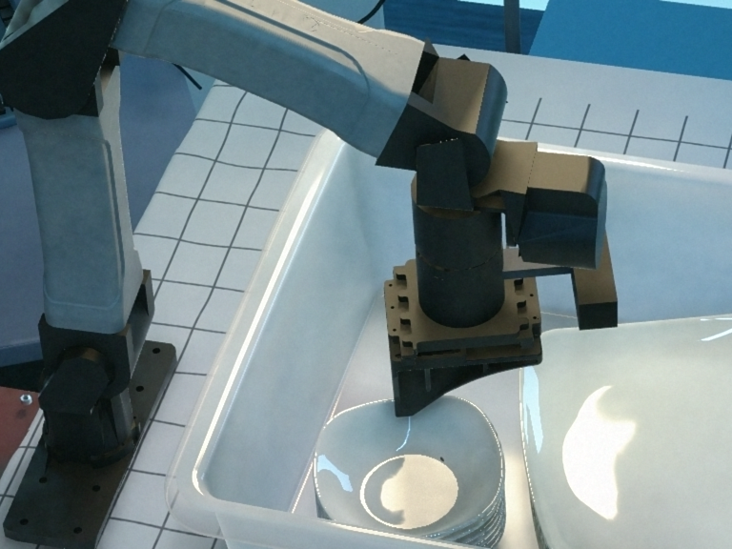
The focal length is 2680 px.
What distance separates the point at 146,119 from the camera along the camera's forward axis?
96.34 inches

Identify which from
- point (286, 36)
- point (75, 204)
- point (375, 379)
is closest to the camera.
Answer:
point (286, 36)

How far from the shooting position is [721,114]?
2162 mm

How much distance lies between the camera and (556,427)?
1.859 meters

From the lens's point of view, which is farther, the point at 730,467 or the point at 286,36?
the point at 730,467

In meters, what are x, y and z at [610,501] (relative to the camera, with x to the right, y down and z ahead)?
(0.165, 0.153, 1.808)

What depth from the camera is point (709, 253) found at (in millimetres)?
1918

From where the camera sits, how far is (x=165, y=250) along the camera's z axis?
208.6 cm

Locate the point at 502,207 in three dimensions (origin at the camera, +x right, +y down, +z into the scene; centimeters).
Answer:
(8.5, -4.2, 167.0)

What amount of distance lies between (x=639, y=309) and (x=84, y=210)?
1.485ft

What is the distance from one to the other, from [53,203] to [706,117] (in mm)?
641

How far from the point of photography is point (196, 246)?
2087mm

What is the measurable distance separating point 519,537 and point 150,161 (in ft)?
2.284

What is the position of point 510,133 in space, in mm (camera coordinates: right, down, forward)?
(117, -113, 2161)

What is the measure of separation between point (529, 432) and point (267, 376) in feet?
0.612

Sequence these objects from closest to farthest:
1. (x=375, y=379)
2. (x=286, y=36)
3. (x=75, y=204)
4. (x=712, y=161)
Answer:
(x=286, y=36) → (x=75, y=204) → (x=375, y=379) → (x=712, y=161)

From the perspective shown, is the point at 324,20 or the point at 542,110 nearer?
the point at 324,20

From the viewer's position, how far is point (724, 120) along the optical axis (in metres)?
2.157

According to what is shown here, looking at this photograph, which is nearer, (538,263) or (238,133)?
(538,263)

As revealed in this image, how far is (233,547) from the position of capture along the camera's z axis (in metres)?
1.732

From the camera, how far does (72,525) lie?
186.5 centimetres

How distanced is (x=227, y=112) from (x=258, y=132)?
0.126ft

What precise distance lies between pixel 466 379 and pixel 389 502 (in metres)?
0.101
